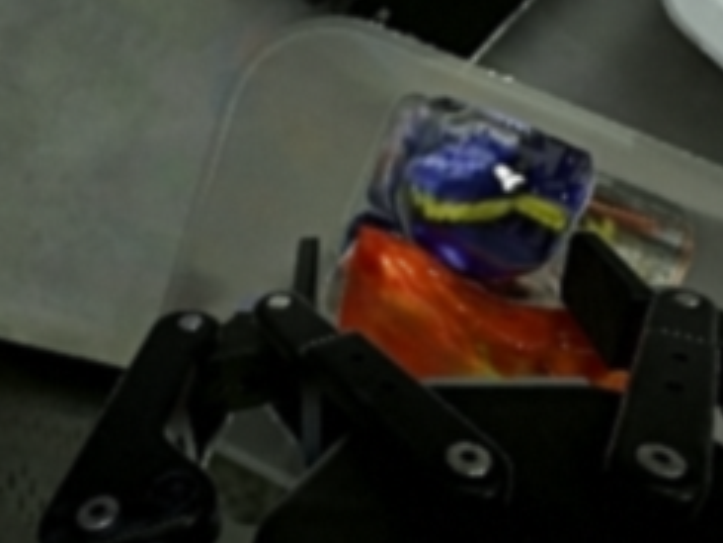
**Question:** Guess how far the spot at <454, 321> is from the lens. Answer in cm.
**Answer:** Roughly 17.0 cm

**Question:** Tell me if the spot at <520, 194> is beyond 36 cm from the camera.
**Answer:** No

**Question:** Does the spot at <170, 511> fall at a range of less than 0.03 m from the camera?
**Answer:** No

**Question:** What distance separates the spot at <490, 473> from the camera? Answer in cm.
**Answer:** Roughly 7.4 cm

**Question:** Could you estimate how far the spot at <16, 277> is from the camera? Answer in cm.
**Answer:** Roughly 32.3 cm

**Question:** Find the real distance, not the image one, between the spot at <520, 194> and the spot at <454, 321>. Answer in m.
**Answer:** Roughly 0.042 m

